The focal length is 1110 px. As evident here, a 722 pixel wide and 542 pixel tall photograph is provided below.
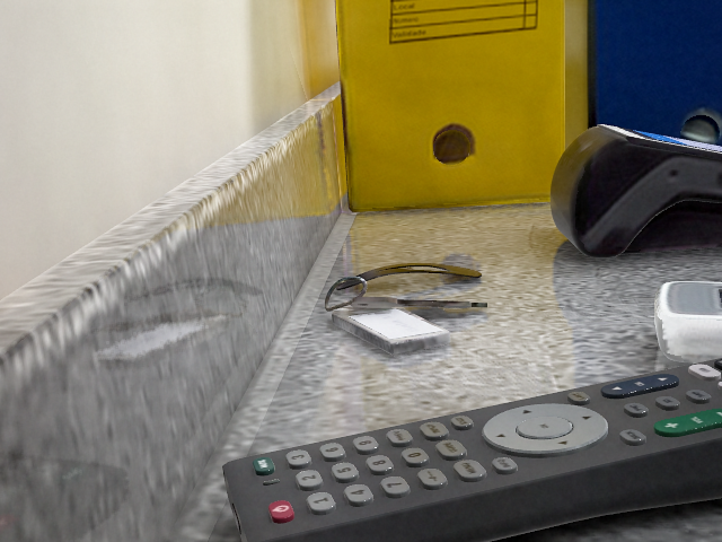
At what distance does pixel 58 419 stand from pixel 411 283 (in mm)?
327

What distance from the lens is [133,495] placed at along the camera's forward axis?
0.836ft

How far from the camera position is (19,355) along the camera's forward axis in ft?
0.644

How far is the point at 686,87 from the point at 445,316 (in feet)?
1.018

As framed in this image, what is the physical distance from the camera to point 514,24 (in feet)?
2.259

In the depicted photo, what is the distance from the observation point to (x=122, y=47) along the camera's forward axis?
328 mm

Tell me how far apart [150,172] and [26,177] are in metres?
0.101

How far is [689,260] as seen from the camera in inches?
21.11

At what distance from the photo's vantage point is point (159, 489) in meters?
0.276

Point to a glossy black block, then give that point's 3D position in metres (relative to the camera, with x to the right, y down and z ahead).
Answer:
[604,218], at (0.118, -0.025, 0.539)

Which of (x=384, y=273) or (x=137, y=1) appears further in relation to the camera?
(x=384, y=273)

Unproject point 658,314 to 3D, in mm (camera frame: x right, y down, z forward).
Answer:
(104, 15, 386)

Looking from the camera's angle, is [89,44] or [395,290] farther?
[395,290]

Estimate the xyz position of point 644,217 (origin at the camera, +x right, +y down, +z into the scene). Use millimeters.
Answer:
(138, -26, 539)

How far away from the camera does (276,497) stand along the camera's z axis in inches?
10.36

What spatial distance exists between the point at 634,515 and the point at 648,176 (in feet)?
0.947

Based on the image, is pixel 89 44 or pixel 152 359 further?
pixel 89 44

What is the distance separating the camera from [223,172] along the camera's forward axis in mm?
407
